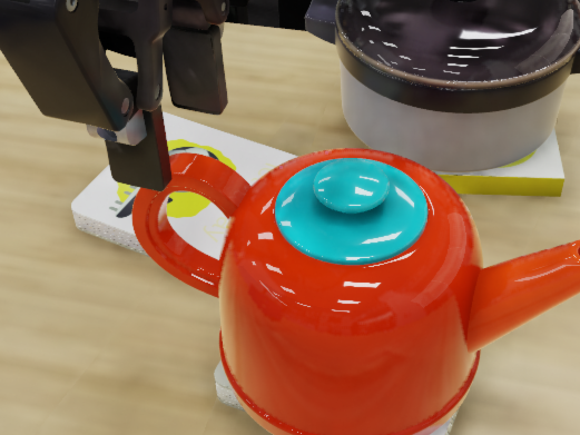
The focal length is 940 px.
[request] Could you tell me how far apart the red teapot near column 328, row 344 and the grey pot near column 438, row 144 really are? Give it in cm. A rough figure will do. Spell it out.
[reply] eighteen centimetres
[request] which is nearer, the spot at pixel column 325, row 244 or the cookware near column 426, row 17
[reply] the spot at pixel column 325, row 244
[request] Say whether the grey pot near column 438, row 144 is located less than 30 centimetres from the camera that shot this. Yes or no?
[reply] no
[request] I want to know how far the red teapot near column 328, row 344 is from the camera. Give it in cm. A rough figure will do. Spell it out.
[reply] thirty-three centimetres
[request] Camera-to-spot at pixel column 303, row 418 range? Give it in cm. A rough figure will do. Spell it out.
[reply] thirty-five centimetres
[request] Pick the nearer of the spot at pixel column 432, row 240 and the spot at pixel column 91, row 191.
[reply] the spot at pixel column 432, row 240
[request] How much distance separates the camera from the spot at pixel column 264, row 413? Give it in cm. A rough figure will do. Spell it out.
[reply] thirty-seven centimetres
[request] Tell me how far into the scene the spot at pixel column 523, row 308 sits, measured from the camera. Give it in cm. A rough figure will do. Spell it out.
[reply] thirty-three centimetres
